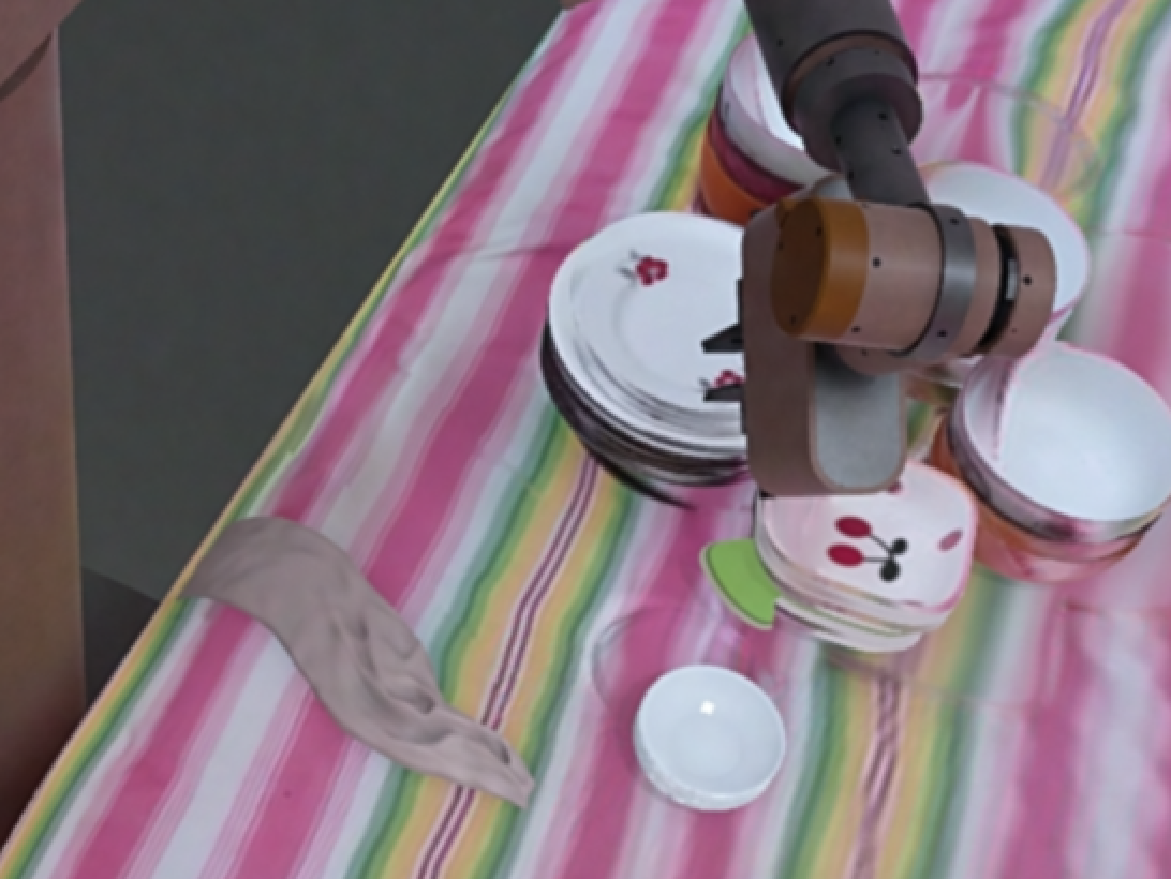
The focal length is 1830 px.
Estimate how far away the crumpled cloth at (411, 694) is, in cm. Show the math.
True size ≈ 22.9 cm
Edges: (216, 540), (533, 790)
Size in pixels = √((533 − 216)² + (790 − 540)²) = 404 px
Distance = focal length × true size ÷ size in pixels = 1830 × 22.9 ÷ 404 = 103.7 cm
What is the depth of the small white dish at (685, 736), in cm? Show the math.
True size ≈ 7.6 cm
Edges: (641, 731), (784, 731)
Size in pixels = 784 − 641 = 143 px
Distance = focal length × true size ÷ size in pixels = 1830 × 7.6 ÷ 143 = 97.3 cm
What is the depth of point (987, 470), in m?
1.01
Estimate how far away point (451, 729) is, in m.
0.96
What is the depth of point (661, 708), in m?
0.97
